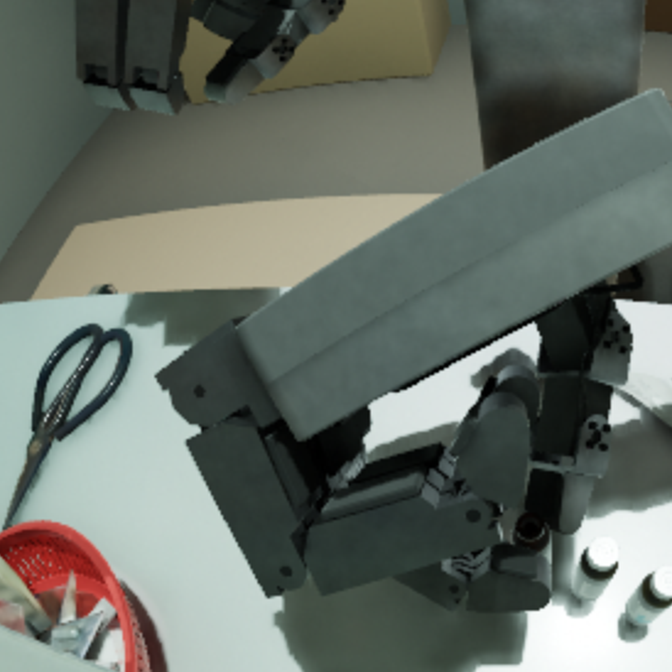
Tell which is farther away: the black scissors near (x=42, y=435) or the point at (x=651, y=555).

The black scissors near (x=42, y=435)

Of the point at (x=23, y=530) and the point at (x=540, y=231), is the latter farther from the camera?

No

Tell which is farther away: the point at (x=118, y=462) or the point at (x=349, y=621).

The point at (x=118, y=462)

